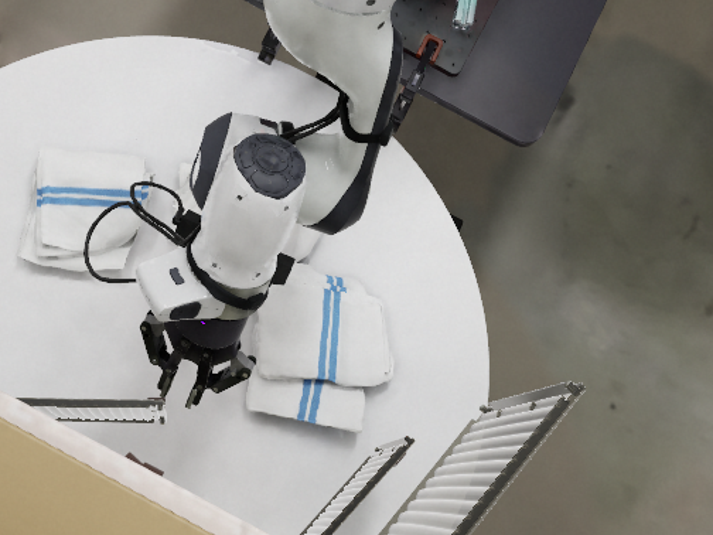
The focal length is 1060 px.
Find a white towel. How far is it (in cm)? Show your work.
Position in the image: (313, 329)
Edges: (309, 421), (337, 277)
Span in the image = sqrt((337 - 309)^2 + (421 - 277)^2) = 147 px
Physical span ≈ 19.9 cm
Depth = focal length * physical span / span in the image = 1060 * 19.9 / 147 = 143.5 cm
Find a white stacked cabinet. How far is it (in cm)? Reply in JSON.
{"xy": [338, 503], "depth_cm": 126.8}
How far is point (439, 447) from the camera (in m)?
1.44
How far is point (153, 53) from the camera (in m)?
1.52
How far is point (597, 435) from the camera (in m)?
2.23
